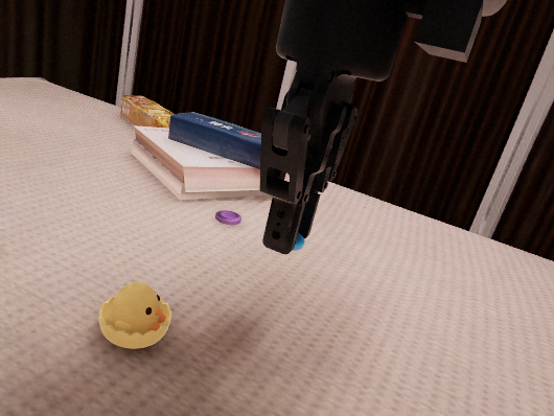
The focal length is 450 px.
depth of the dark blue long box seen at (229, 134)
Round it.

Approx. 59 cm

how far the dark blue long box seen at (229, 134) from the flat rectangular block seen at (194, 175)
Round it.

Approx. 8 cm

I need to know which is nearer the camera, the small yellow toy chick seen at (133, 298) or the flat rectangular block seen at (194, 175).

The small yellow toy chick

is point (315, 77) closer than 10 cm to the camera
(Y/N)

N

